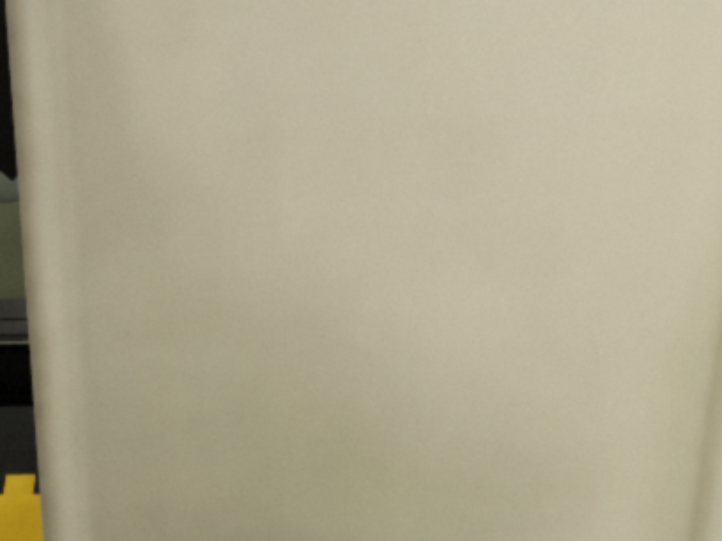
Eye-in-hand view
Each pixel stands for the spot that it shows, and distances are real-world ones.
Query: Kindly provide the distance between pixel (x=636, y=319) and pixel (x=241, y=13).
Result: 1.5 in
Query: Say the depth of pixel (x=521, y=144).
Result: 4.5 in
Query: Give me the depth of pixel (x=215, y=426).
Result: 4.8 in
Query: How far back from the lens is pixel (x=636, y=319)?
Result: 4.8 in
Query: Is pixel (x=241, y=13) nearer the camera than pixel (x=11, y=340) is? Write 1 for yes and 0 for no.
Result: 1
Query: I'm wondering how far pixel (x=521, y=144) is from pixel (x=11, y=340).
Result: 4.5 in
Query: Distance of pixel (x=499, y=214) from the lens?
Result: 4.6 in
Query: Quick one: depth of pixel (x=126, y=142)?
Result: 4.4 in
